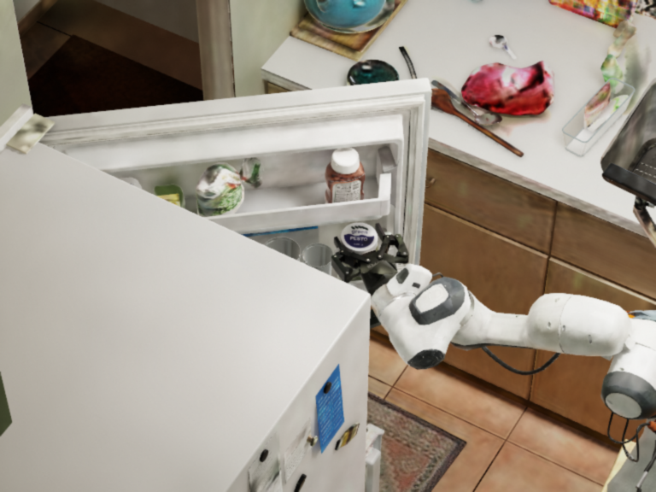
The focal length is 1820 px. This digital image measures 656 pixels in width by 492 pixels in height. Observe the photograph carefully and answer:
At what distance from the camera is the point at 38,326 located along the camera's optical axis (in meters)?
3.080

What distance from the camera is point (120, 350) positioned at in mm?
3048

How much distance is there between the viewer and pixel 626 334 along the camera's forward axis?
129.13 inches

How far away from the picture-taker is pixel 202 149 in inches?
134.86

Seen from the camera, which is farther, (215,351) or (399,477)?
(399,477)

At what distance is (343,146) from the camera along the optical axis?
3.449m

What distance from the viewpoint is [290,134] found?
3.449 meters

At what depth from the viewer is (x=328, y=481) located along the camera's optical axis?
3.359 meters

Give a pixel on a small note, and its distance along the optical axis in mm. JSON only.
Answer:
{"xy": [303, 438], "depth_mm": 3113}

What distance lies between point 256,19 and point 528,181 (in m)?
0.762

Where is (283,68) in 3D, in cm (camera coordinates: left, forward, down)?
(11.1, 451.9, -44.1)

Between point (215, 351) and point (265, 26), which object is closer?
point (215, 351)

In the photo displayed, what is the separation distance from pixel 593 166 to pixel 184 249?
1.428 metres

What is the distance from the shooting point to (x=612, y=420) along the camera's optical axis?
4.761 metres

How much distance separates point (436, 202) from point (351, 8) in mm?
523

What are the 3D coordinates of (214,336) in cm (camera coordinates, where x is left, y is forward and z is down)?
(19.1, 306.8, 15.4)

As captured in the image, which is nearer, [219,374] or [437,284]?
[219,374]

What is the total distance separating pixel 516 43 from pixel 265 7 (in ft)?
2.142
